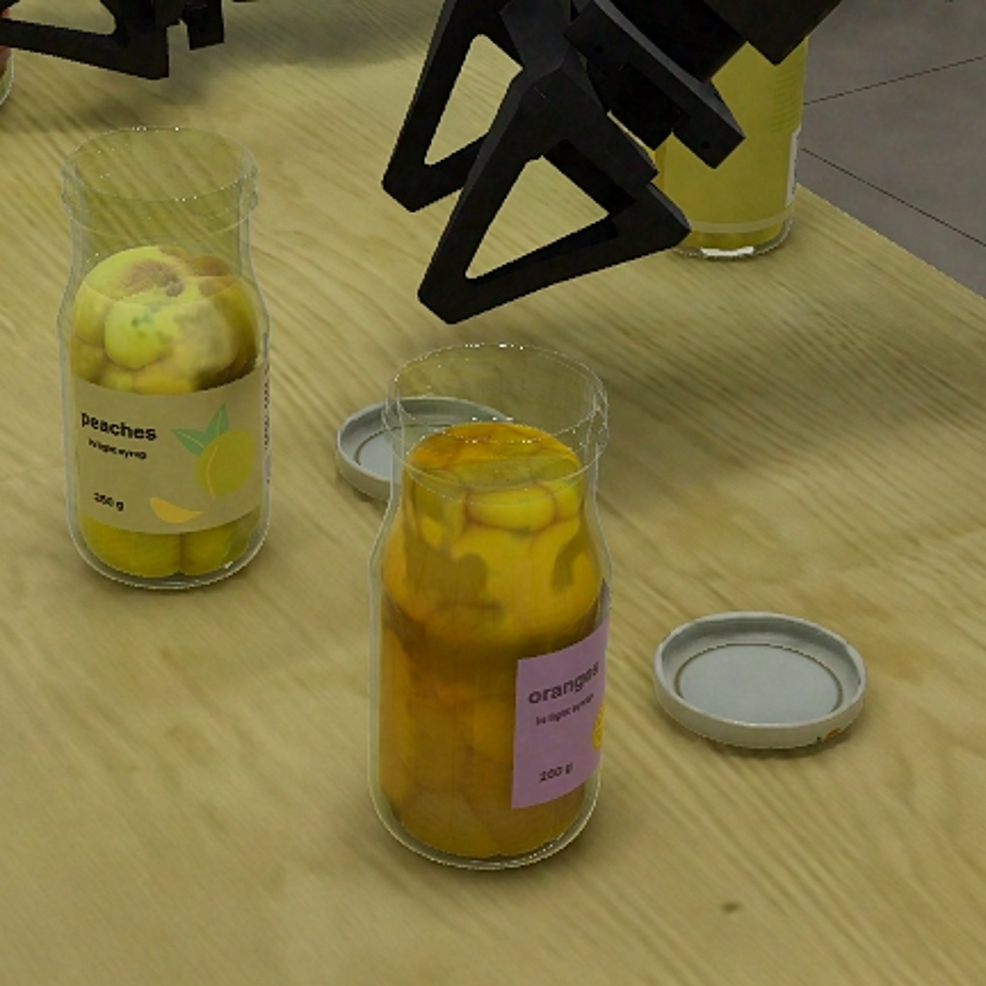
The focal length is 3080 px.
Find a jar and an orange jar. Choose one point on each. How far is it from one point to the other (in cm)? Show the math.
Jar: at (167, 256), depth: about 85.2 cm
Orange jar: at (464, 599), depth: about 74.6 cm
Difference across the image: about 12.2 cm
Depth difference = 85.2 - 74.6 = 10.6 cm
Straight-line distance = sqrt(difference across the image^2 + depth difference^2) = sqrt(12.2^2 + 10.6^2) = 16.2 cm
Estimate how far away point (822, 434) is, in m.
0.997
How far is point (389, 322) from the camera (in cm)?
106.1
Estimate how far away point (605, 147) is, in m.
0.883
